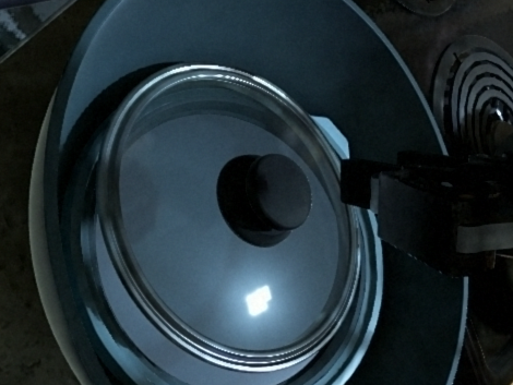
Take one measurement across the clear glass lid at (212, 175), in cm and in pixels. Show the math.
True span ~ 18.7 cm
Endpoints: (174, 65), (280, 369)
Span in pixels = sqrt((280 - 174)**2 + (369 - 65)**2) = 322 px
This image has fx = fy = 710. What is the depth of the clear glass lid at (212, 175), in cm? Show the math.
Distance = focal length * true span / span in pixels = 710 * 18.7 / 322 = 41.2 cm
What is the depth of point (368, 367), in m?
0.455
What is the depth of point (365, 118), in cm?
49.3
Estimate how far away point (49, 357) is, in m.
0.393
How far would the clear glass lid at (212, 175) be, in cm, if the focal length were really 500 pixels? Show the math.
Distance = focal length * true span / span in pixels = 500 * 18.7 / 322 = 29.0 cm
